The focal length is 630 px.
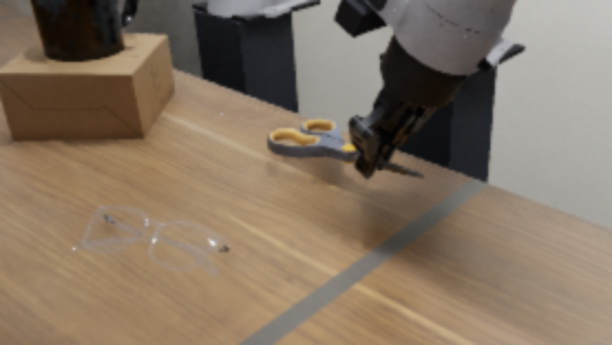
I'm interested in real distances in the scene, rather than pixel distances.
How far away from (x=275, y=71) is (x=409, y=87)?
869 millimetres

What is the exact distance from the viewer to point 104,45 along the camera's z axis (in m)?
0.812

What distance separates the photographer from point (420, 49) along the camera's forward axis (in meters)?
0.492

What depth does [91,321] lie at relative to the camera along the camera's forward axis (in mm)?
535

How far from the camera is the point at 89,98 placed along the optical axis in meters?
0.795

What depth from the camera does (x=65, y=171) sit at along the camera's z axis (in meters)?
0.758

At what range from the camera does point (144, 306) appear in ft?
1.787

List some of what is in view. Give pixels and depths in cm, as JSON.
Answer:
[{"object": "cardboard box", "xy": [85, 107], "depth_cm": 80.1}, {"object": "cup", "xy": [80, 18], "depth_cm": 78.4}, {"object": "clear glasses", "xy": [191, 253], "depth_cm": 56.1}, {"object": "grey scissors", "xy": [336, 147], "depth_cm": 67.5}]

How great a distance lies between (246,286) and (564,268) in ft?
0.911

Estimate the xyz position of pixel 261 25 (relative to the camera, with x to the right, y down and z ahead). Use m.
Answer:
(-0.080, -0.299, 1.304)

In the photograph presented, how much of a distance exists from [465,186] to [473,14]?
25.4 cm

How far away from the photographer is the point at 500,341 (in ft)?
1.527

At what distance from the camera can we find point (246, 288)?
0.551 meters

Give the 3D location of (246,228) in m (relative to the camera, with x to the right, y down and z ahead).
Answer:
(-0.051, 0.053, 0.629)

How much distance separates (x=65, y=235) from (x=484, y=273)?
391mm
